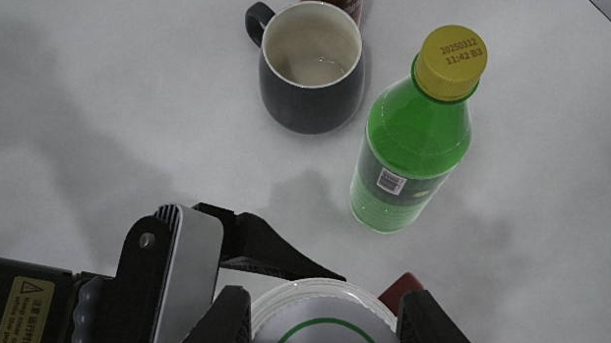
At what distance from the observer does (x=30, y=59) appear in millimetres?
521

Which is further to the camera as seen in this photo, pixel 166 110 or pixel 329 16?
pixel 166 110

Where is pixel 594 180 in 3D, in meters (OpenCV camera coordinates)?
(0.259, 0.008, 0.480)

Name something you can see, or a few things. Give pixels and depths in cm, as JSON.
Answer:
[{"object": "dark gray mug", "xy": [306, 32], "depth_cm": 48.3}, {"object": "green soda bottle", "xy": [398, 159], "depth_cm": 30.3}]

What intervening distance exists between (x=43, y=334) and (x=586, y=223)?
431mm

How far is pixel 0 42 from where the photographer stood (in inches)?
20.74

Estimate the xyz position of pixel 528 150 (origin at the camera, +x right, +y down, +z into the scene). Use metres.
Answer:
(0.203, -0.019, 0.489)

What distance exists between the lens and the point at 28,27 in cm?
53.2

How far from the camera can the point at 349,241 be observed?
1.516 ft

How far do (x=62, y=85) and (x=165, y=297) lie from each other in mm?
395

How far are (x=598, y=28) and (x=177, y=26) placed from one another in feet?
1.352

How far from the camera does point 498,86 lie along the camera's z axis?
511 mm

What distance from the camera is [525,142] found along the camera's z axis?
0.492 m

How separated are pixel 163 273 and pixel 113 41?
40.0 cm

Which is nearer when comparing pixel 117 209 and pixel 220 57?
pixel 117 209

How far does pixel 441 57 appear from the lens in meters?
0.241

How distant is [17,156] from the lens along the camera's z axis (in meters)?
0.488

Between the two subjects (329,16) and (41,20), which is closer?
(329,16)
